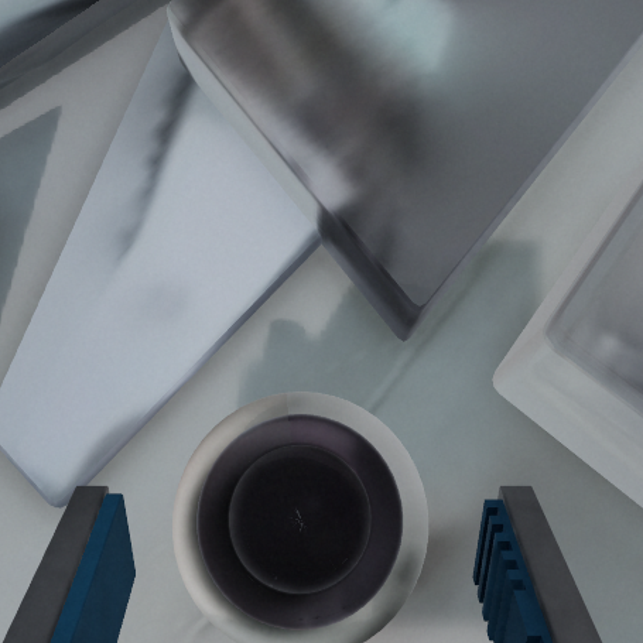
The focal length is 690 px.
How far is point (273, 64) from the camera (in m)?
0.230
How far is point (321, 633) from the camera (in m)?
0.108
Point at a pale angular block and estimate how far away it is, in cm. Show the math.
Pixel: (112, 305)
Opposite edges: (66, 243), (243, 323)
Size in pixels = √((243 - 66)² + (323 - 243)²) = 194 px
Physical size ≈ 6.8 cm
Distance from the camera = focal length · physical size / size in pixels = 690 · 6.8 / 194 = 24.2 cm
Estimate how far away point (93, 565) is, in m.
0.111
